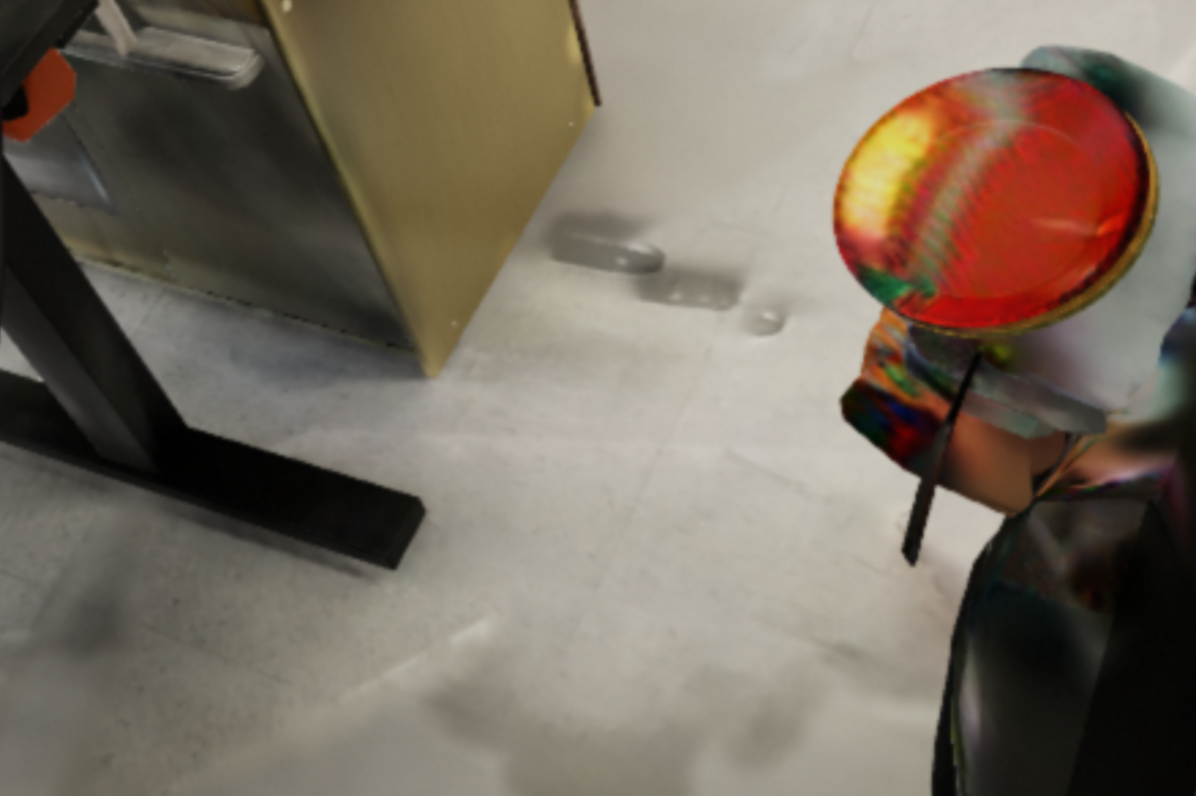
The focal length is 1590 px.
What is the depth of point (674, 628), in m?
1.39
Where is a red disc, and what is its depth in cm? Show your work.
Location: (935, 194)
Opposite edges: (834, 197), (1149, 197)
Span in pixels = 1149 - 834 = 315 px
True span ≈ 14.2 cm
Distance = focal length · true span / span in pixels = 1590 · 14.2 / 315 = 71.7 cm
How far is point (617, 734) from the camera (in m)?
1.34
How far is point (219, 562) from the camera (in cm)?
152.3
